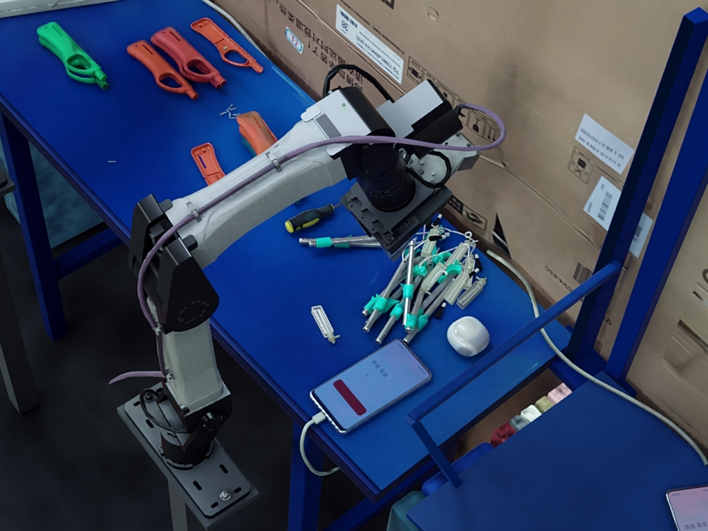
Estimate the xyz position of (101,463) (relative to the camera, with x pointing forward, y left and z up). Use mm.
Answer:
(2499, 483, -380)

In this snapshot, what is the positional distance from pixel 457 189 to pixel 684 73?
564mm

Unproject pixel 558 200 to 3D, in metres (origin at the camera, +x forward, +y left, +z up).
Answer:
(1.743, -0.273, 0.087)

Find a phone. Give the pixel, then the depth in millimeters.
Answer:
(347, 405), 1740 millimeters

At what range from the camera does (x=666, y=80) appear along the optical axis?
1398 millimetres

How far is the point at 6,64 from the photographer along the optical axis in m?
2.079

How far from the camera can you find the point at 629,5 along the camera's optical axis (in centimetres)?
144.5

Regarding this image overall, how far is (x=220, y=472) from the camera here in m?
1.658

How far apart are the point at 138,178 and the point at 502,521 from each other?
74.8 centimetres

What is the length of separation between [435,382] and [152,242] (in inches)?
23.24

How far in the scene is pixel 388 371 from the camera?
177.5 centimetres

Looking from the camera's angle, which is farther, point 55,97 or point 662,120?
point 55,97

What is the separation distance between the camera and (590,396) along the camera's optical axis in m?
1.783

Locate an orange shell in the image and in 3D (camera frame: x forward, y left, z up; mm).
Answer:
(144, 52), at (2093, 337, 343)

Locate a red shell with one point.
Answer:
(188,51)

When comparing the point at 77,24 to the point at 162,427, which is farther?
the point at 77,24

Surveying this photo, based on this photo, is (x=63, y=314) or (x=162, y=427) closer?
(x=162, y=427)

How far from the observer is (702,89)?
4.559 feet

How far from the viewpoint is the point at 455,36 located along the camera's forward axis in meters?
1.699

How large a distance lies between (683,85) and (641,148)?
106 millimetres

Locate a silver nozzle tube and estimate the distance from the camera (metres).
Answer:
(318, 243), 1.877 metres
